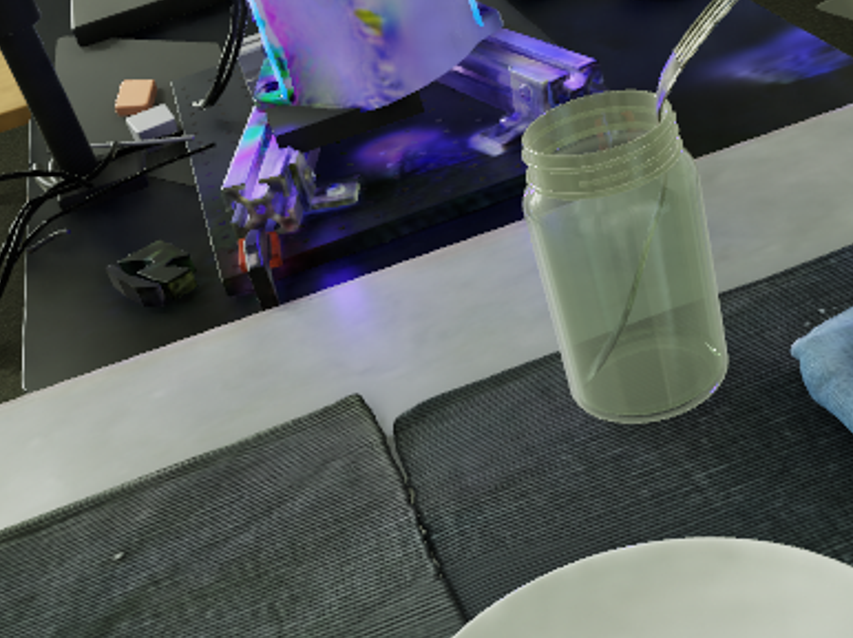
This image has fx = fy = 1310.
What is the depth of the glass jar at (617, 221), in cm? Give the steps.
Physical size ≈ 14.5 cm
Endpoints: (587, 97), (667, 418)
Apparent size = √((667 − 587)² + (418 − 97)²) = 331 px
Depth = focal length × physical size / apparent size = 1310 × 14.5 / 331 = 57.4 cm
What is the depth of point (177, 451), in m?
0.68
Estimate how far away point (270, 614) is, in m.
0.56
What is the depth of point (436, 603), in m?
0.54
